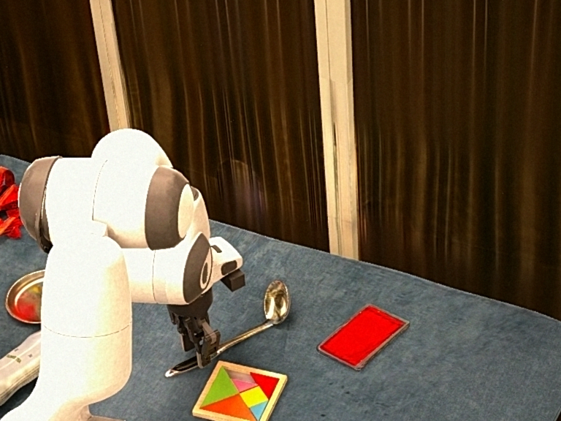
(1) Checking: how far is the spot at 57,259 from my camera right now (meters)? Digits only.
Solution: 1.94
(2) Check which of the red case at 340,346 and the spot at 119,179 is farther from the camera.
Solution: red case at 340,346
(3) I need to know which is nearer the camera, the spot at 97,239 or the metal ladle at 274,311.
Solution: spot at 97,239
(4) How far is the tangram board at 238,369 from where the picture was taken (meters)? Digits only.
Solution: 2.63
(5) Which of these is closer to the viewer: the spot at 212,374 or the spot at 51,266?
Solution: spot at 51,266
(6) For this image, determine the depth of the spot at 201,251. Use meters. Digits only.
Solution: 2.39
